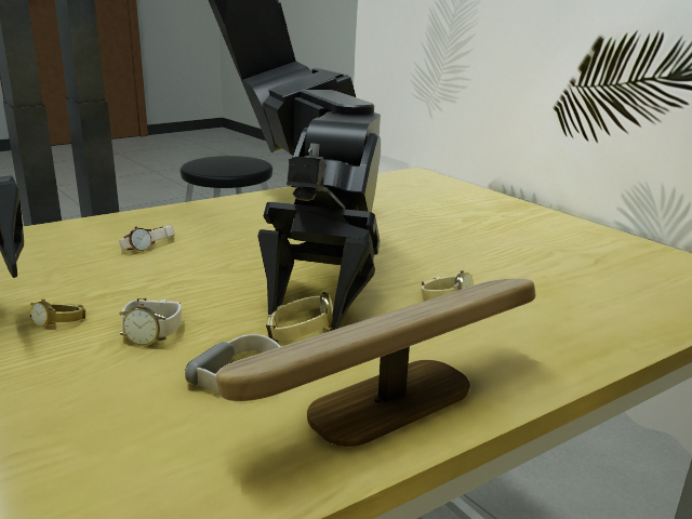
1. does the camera sit more than 900 millimeters from the brown wooden watch stand located at [391, 343]
No
2. What's the camera depth reading for the small watch located at [60, 311]? Tell me briefly.
I'd say 550 millimeters.
3. Point [2, 38] vs the white strap watch located at [137, 324]: is the first one nearer the camera?
No
4. Does the gap between the lens and point [374, 403] exceed 1000 millimeters?
No
5. What's the distance to point [115, 471] from the camera position? Tell me briefly.
Around 388 millimeters.
